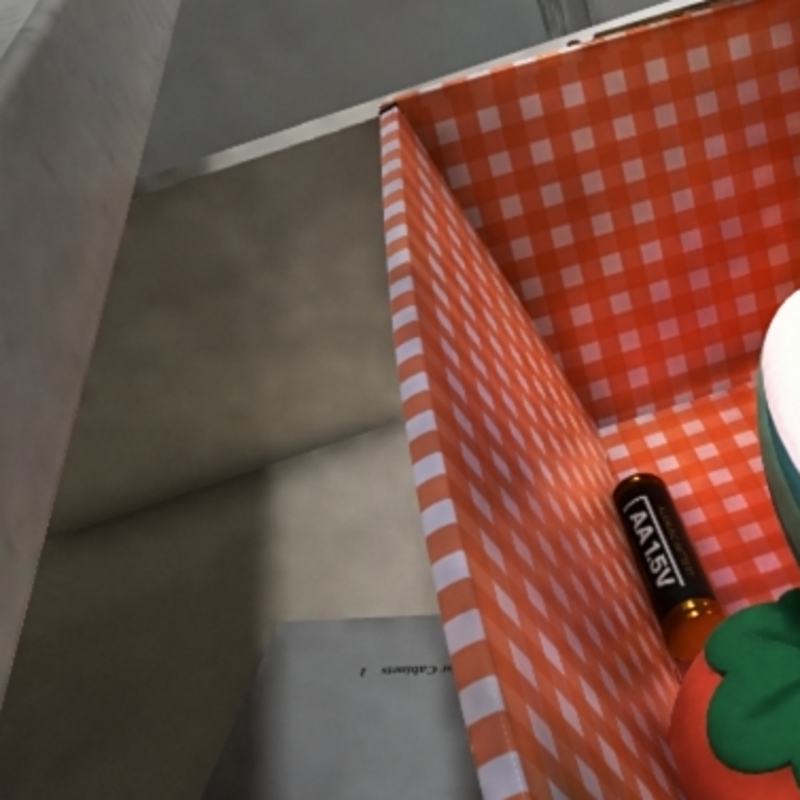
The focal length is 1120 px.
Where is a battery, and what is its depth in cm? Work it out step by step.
Position in the image: (656, 548)
Edges: (641, 575), (697, 553)
Span in the image = sqrt((697 - 641)**2 + (575 - 553)**2) = 60 px
Physical span ~ 1.4 cm
Distance = focal length * physical span / span in the image = 1120 * 1.4 / 60 = 26.1 cm
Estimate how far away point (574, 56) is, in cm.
26.5
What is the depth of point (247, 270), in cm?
31.0
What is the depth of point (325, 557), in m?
0.307
